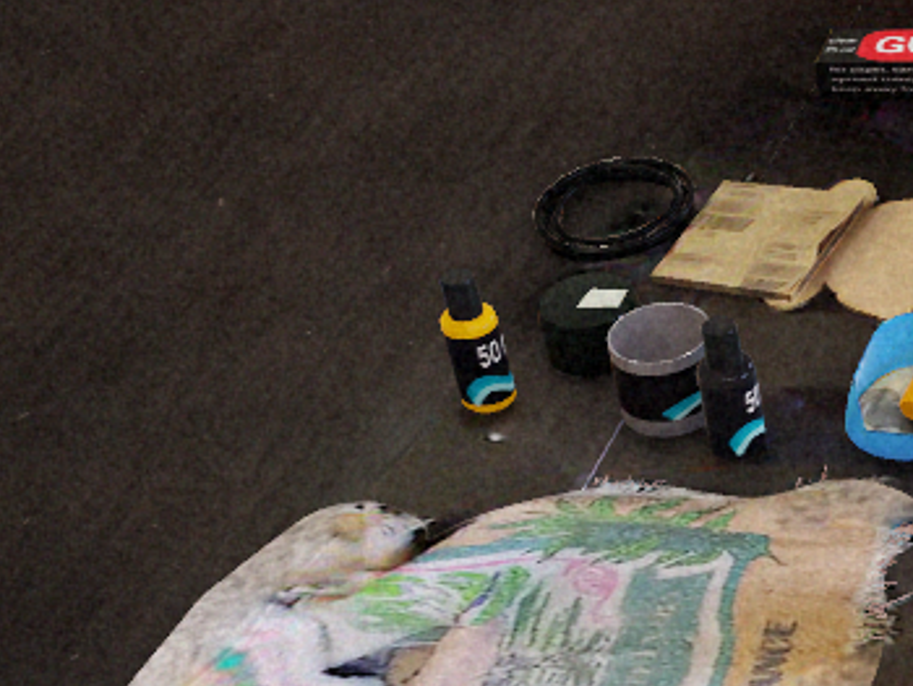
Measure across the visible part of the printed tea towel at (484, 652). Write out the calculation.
Physical size: about 39.7 cm
Edges: (164, 643), (879, 665)
Size in pixels = sqrt((879 - 164)^2 + (665 - 643)^2) = 715 px
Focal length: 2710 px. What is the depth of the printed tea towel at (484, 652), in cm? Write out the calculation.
Depth = focal length * physical size / size in pixels = 2710 * 39.7 / 715 = 150.5 cm
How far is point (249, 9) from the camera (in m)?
2.118
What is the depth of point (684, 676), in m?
1.431
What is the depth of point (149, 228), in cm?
187.4
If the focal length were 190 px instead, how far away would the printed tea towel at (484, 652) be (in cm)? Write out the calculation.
Depth = focal length * physical size / size in pixels = 190 * 39.7 / 715 = 10.5 cm
